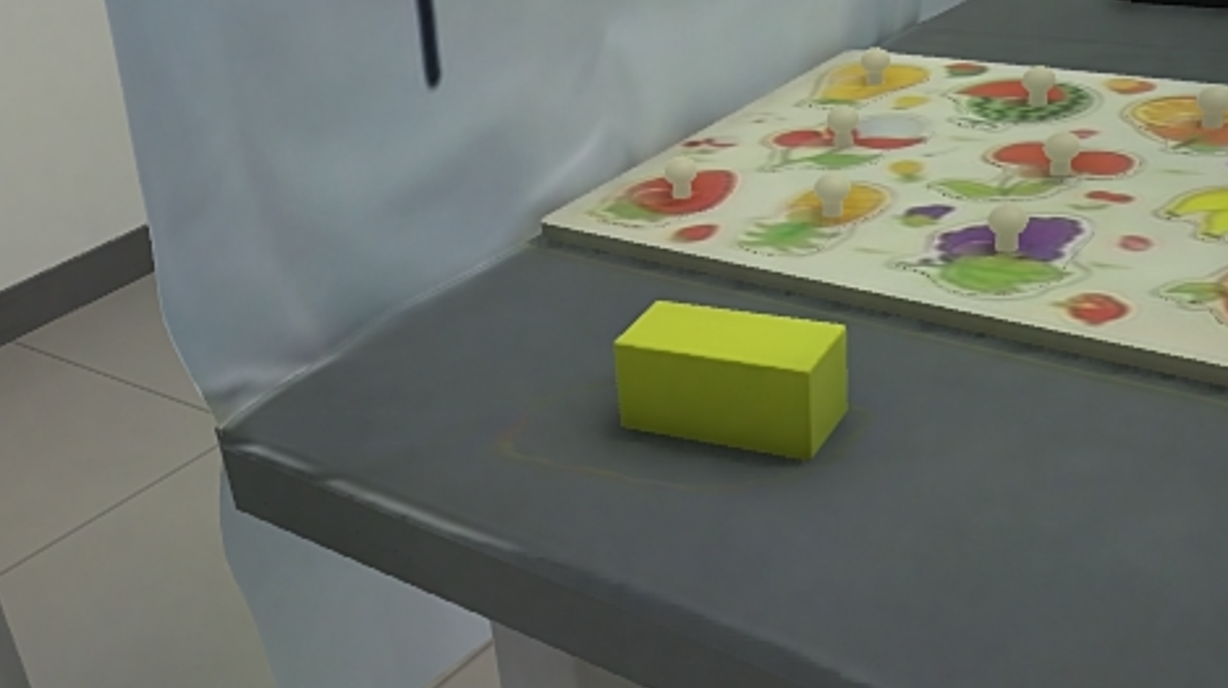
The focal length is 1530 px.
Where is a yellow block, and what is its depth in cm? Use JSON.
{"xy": [700, 359], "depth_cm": 41.0}
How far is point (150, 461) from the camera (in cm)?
202.9
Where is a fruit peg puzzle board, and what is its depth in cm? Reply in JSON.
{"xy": [1077, 309], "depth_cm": 44.9}
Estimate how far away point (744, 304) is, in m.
0.50
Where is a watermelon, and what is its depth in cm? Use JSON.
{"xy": [1017, 103], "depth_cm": 60.3}
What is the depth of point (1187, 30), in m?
0.67
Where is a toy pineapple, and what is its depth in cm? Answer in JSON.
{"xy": [802, 234], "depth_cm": 52.3}
